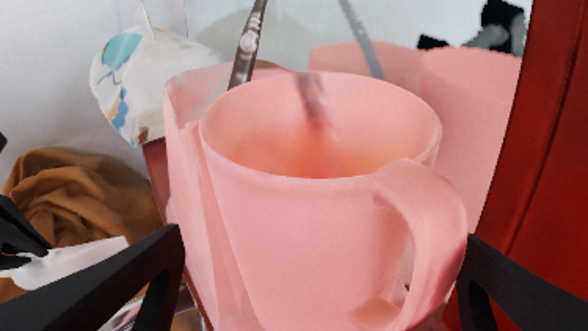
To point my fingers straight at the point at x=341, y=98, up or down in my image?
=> up
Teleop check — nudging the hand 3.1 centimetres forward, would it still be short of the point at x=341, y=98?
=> yep
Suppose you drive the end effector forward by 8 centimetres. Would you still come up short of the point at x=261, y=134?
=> nope
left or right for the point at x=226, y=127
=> left
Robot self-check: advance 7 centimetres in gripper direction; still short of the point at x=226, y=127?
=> nope
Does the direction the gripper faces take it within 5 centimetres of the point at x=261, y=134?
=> yep
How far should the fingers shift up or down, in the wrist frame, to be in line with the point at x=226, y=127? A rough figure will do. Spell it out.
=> up two centimetres
